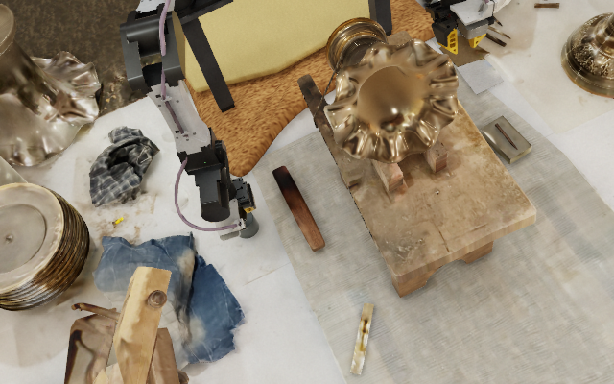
Q: How far is the low wooden work bench seen at (466, 200) from me, looking through this camera?
A: Approx. 3.7 feet
Q: From the camera, how far is the grey brown rectangular block seen at (522, 143)?
A: Approx. 4.8 feet
Q: What depth does the camera see the metallic fluted vase seen at (393, 104) at?
A: Approx. 3.8 feet
Q: How far does the curved reddish-brown bar seen at (303, 212) lie from the point of view of this shot?
A: Approx. 4.8 feet
Q: Camera-wise, the spot at pixel (430, 221) or the spot at pixel (501, 157), which is closer?
A: The spot at pixel (430, 221)
Q: the spot at pixel (271, 211) vs the spot at pixel (366, 383), which is further away
A: The spot at pixel (271, 211)
Q: The grey brown rectangular block seen at (522, 143) is how far from the metallic fluted vase seen at (393, 104)?
A: Approx. 1.5 feet
